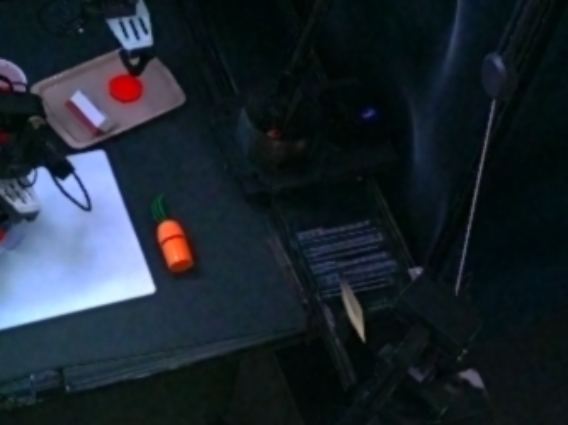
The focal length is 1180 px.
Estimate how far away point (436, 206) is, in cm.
184.2
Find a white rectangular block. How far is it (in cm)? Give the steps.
Pixel: (90, 106)
Opposite edges: (76, 93), (109, 129)
Apparent span = sqrt((109 - 76)^2 + (129 - 93)^2) = 49 px
Actual span: about 7.7 cm
Distance = focal length * actual span / apparent span = 1180 * 7.7 / 49 = 185.4 cm
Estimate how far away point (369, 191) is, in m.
1.960
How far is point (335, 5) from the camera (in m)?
2.002
